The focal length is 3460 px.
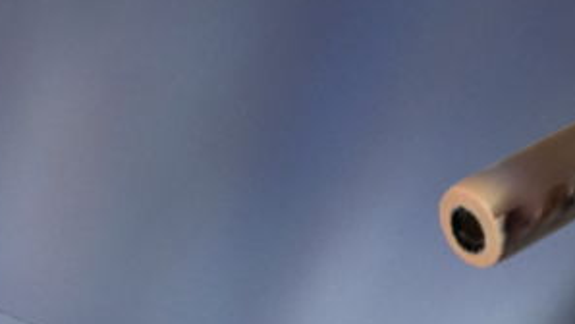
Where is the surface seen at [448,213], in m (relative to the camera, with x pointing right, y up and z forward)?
(0.056, -0.018, 1.199)

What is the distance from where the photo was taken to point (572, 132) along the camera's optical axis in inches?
47.95

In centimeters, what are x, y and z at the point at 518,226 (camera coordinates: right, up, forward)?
(7.9, -2.2, 118.7)

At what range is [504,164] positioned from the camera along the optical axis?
3.937 feet

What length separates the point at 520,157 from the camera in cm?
120.4

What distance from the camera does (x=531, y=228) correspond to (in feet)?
3.913

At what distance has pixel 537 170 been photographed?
1198mm

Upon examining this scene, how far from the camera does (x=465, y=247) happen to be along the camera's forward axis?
3.935 ft

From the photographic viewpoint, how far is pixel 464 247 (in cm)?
120.0

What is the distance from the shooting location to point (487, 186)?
1.188m

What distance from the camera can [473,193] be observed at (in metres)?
1.186
